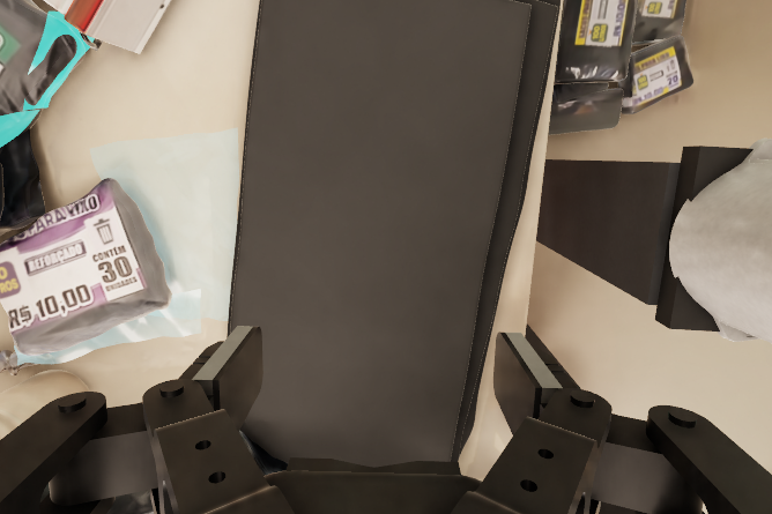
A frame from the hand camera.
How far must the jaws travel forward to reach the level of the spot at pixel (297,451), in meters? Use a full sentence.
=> Along the tool axis, the spot at pixel (297,451) sits beyond the tool tip by 0.264 meters.
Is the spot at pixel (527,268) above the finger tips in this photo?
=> Yes.
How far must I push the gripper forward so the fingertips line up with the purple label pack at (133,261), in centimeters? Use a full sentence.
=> The fingertips would draw level with the purple label pack at (133,261) after a forward move of 25.7 centimeters.
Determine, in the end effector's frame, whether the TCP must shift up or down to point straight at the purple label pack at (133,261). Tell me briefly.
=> The gripper should go down.
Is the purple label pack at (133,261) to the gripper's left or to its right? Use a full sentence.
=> In this image, the purple label pack at (133,261) sits on the gripper's left.
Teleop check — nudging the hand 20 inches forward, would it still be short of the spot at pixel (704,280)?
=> No.
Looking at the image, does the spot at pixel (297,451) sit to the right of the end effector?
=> No.
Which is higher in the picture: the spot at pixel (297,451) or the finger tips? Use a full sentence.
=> In the picture, the finger tips appear higher than the spot at pixel (297,451).
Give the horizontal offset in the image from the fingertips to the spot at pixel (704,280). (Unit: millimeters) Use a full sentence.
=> The lateral move that lines the hand up with the spot at pixel (704,280) is 279 millimeters to the right.
